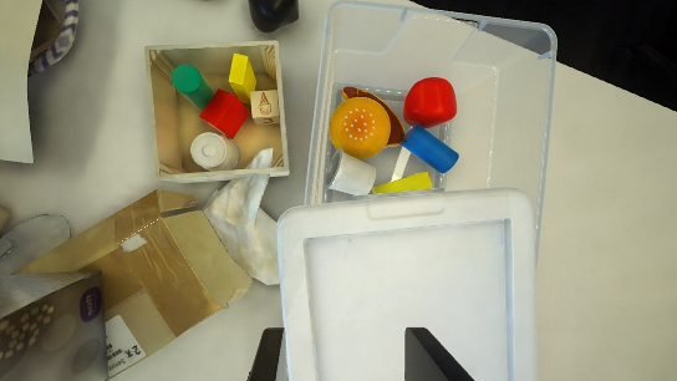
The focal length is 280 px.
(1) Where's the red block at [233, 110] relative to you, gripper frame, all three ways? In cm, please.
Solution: left: 9.4 cm; up: 14.7 cm; forward: 21.4 cm
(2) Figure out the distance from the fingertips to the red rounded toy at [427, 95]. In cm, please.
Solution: roughly 28.5 cm
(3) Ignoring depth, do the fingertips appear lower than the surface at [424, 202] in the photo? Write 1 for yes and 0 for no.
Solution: 1
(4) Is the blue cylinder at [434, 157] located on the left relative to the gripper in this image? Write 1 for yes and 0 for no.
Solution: 0
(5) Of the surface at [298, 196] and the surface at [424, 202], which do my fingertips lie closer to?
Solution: the surface at [424, 202]
